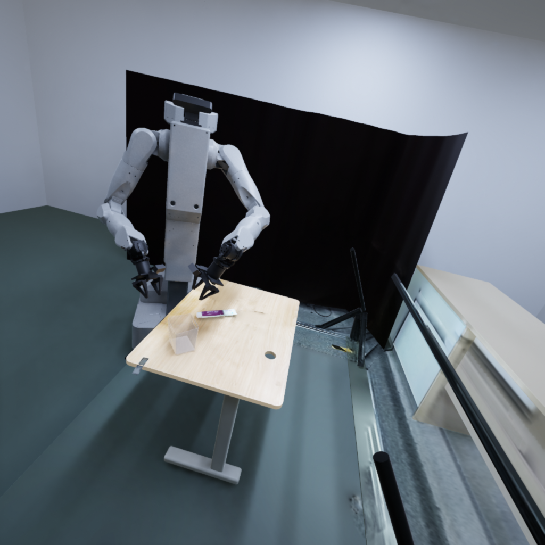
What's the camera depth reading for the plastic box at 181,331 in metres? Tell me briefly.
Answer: Close to 1.18 meters.
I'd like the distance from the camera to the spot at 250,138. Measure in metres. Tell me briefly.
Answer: Somewhere near 2.42 meters.
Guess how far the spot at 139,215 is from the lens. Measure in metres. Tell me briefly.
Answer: Maybe 2.77 meters.
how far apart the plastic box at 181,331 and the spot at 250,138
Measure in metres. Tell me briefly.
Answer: Approximately 1.88 meters.
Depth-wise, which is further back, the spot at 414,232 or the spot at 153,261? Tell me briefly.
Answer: Probably the spot at 153,261.
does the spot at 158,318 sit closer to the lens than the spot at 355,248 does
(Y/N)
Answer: Y.
